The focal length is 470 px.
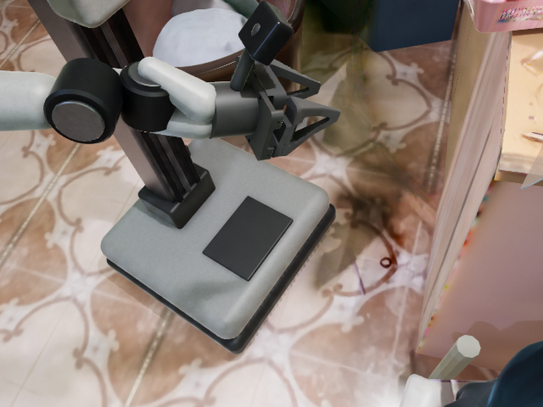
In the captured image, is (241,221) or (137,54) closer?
(137,54)

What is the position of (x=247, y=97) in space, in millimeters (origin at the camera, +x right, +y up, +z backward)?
(-24, 106, -471)

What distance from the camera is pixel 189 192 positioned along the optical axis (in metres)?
1.201

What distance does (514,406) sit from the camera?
0.484 m

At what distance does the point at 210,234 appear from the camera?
1.221m

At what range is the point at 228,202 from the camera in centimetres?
126.7

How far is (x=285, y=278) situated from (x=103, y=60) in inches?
27.25

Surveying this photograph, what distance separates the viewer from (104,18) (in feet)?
2.103

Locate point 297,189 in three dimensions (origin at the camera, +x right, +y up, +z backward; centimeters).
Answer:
(6.9, 3.7, -125.9)

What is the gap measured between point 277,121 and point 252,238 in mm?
751

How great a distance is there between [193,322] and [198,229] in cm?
23.9

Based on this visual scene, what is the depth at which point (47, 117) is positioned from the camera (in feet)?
1.409

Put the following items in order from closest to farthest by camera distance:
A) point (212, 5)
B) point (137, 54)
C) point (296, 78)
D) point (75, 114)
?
1. point (75, 114)
2. point (296, 78)
3. point (137, 54)
4. point (212, 5)

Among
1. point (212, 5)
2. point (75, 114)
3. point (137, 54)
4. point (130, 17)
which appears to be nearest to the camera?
point (75, 114)

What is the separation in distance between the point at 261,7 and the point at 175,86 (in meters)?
0.108

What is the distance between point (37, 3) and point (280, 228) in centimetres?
70.7

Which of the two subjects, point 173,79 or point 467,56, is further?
point 467,56

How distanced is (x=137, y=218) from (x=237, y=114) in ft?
2.915

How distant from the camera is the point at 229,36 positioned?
144.1 cm

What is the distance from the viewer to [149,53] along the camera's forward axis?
1528mm

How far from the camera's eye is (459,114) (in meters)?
1.231

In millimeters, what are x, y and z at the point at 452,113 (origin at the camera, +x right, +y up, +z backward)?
(548, 273, -1430)

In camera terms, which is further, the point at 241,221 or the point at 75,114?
the point at 241,221
